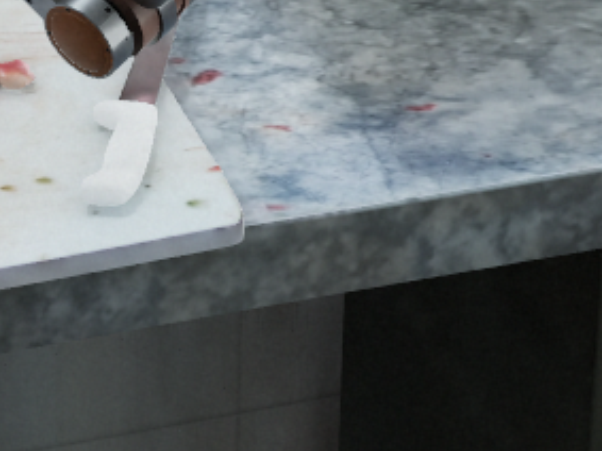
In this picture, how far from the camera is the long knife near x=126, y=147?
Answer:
That's 2.95 metres.
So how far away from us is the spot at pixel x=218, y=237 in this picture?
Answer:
Looks like 2.90 metres.
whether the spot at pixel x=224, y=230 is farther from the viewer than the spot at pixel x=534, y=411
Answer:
Nope
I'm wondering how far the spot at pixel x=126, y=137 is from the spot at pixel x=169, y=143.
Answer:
The distance is about 0.05 metres.
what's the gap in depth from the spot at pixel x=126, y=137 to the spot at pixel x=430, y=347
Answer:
0.59 metres, approximately.
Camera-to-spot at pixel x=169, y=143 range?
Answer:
3.00 metres or so.
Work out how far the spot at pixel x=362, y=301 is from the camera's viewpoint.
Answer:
3.70 metres from the camera.
